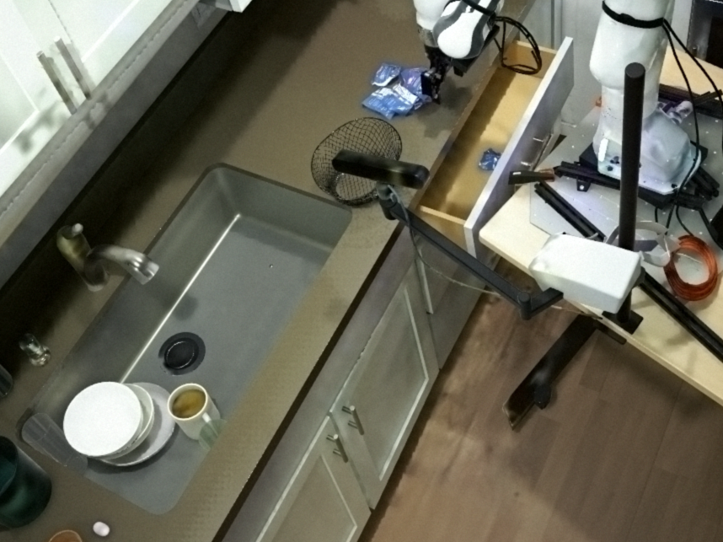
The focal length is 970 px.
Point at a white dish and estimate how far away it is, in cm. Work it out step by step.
Pixel: (102, 412)
Endpoints: (64, 418), (143, 418)
Size in pixels = 143 - 64 = 79 px
Actual size: about 16.1 cm
Distance = focal length * actual size / size in pixels = 970 * 16.1 / 79 = 197.7 cm
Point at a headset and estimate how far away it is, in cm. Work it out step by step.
Pixel: (583, 276)
Endpoints: (535, 279), (668, 262)
Size in pixels = sqrt((668 - 535)^2 + (279 - 262)^2) = 134 px
Actual size: about 23.9 cm
Distance = focal length * actual size / size in pixels = 970 * 23.9 / 134 = 173.0 cm
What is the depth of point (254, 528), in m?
1.853
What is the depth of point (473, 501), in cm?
255.8
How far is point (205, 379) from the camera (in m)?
2.128
